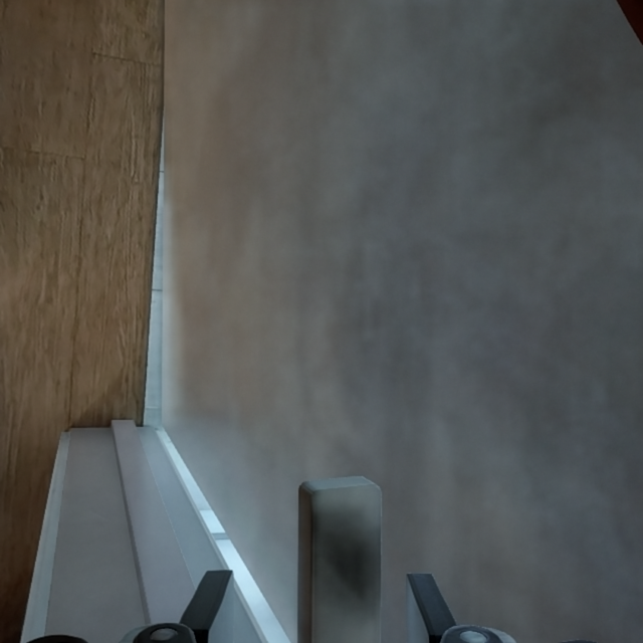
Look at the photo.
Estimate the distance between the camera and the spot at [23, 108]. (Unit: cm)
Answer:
98.7
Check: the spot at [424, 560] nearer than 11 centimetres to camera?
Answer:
no
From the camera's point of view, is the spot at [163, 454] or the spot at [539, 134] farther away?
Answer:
spot at [163, 454]
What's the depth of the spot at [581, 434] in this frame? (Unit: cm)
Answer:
16.6
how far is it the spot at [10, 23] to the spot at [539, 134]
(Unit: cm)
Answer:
104.5
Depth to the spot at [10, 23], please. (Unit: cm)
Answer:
97.6
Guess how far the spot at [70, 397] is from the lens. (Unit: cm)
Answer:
103.2
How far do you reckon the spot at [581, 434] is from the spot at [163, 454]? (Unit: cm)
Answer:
79.2
